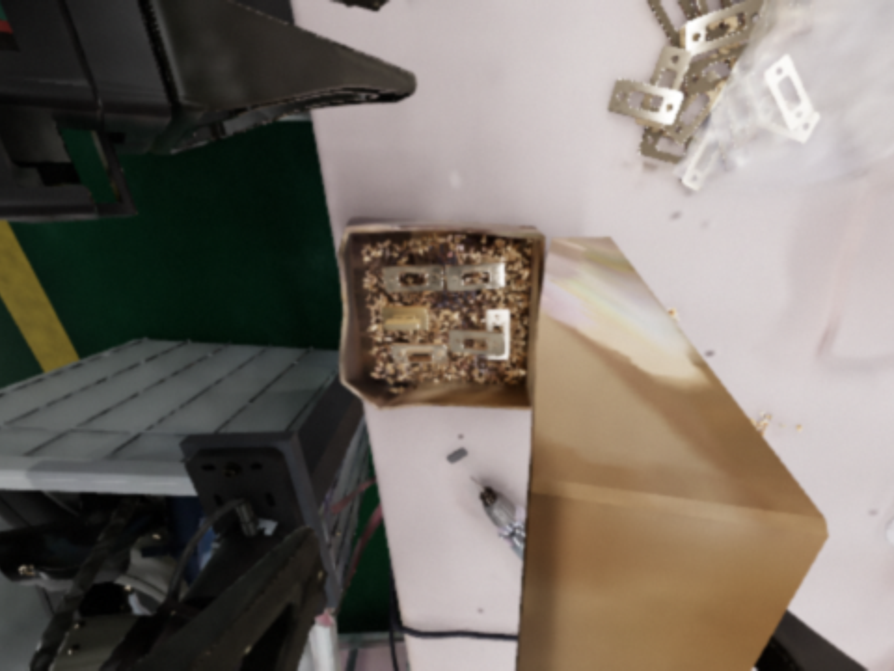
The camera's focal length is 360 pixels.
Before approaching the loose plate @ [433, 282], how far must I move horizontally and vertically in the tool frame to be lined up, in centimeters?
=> The alignment correction needed for the loose plate @ [433, 282] in the end effector's frame is 3.4 cm left and 2.0 cm up.
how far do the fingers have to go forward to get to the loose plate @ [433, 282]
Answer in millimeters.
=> Approximately 164 mm.
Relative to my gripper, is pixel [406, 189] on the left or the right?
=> Left for pixel [406, 189].
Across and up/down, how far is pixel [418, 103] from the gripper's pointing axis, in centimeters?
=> Aligning the claw with pixel [418, 103] in the end effector's frame takes 3.9 cm left and 12.0 cm up.
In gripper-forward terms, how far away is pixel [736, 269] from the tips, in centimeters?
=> Roughly 18.6 cm ahead of the tips.
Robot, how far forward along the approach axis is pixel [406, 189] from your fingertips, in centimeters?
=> Approx. 18.0 cm.
